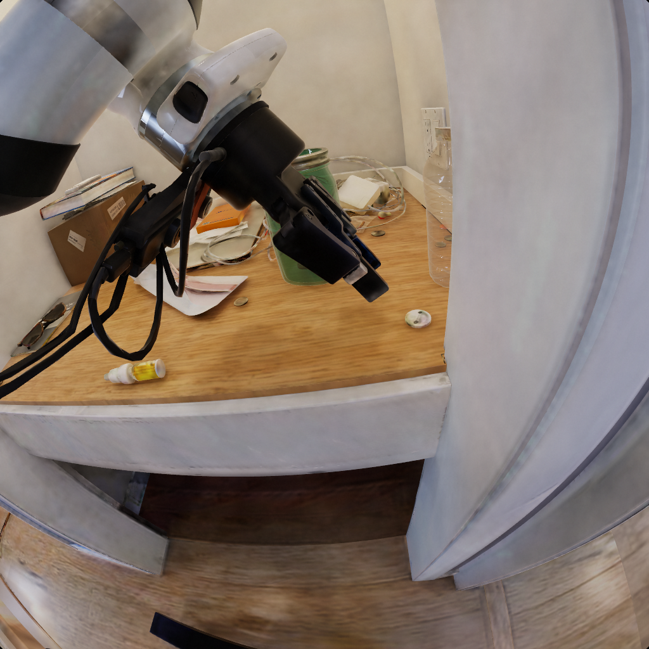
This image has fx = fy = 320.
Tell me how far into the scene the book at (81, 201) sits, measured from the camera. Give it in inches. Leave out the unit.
19.5

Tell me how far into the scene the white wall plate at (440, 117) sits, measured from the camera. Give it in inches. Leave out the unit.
16.3

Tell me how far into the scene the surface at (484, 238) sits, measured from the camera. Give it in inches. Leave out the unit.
6.2

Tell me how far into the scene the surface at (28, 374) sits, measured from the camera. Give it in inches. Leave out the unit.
4.4

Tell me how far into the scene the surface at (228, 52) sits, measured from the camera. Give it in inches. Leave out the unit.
4.5

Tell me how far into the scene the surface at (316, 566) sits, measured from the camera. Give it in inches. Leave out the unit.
27.6

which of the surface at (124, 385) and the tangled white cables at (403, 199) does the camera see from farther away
tangled white cables at (403, 199)

